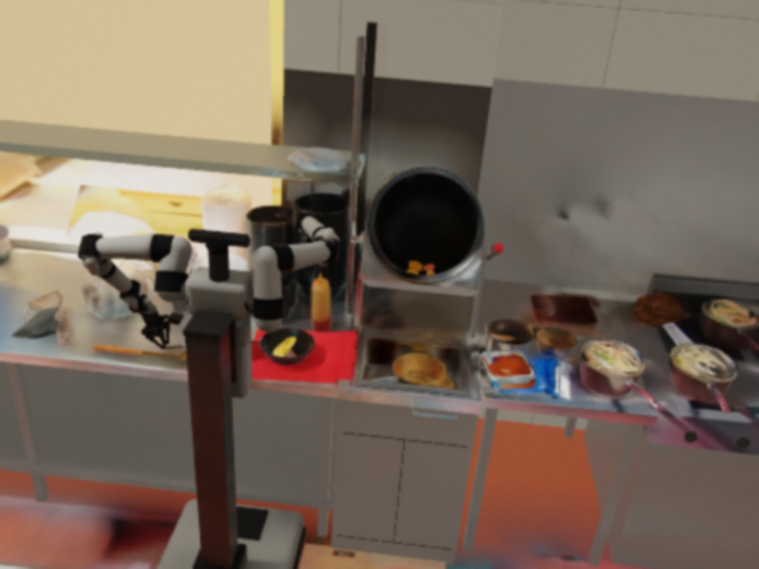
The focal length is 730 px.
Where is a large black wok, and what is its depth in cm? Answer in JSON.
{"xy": [449, 237], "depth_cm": 285.5}
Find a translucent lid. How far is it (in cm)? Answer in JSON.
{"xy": [312, 154], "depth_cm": 277.2}
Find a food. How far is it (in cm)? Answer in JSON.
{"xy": [704, 365], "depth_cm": 262.8}
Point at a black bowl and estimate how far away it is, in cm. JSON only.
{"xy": [309, 343], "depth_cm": 270.7}
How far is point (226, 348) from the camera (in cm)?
212.6
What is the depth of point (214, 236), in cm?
209.8
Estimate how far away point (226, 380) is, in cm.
216.3
